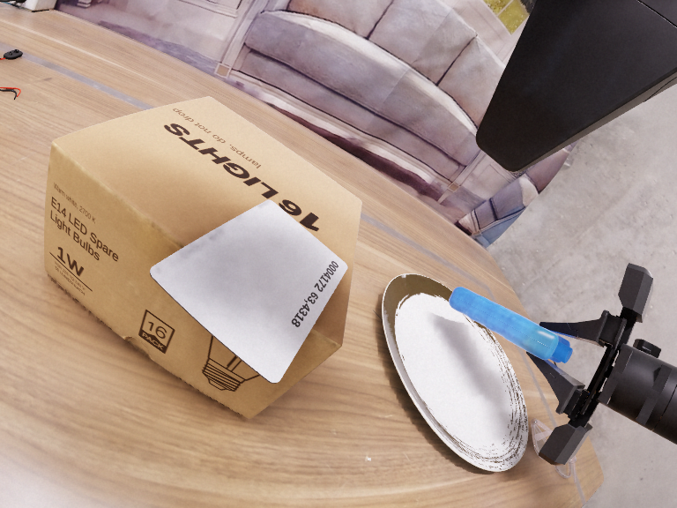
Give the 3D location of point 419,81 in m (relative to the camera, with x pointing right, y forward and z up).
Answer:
(0.167, 0.583, 0.356)

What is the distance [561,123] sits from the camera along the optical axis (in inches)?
1.75

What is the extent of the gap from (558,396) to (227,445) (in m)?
0.261

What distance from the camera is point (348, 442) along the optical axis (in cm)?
18.9

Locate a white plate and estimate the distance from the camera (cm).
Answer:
(480, 373), 35.6 cm

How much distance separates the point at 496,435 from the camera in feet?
0.925

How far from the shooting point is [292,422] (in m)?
0.177

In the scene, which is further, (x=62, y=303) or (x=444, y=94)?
(x=444, y=94)

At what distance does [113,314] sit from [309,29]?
582 millimetres

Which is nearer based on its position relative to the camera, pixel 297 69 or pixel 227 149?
pixel 227 149

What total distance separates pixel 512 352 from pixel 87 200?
59.2 centimetres

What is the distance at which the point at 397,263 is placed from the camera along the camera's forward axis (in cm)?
43.2

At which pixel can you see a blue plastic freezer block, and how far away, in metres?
(464, 301), 0.316 metres

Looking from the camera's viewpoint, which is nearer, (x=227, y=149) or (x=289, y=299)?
(x=289, y=299)

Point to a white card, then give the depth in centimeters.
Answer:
[278,263], 13.1 centimeters

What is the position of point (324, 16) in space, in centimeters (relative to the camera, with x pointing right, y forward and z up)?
(-2.5, 47.9, 43.8)

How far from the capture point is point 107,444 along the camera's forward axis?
10.3 centimetres

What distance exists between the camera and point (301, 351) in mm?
126

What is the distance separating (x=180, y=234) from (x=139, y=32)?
630 millimetres

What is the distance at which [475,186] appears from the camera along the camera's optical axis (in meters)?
0.772
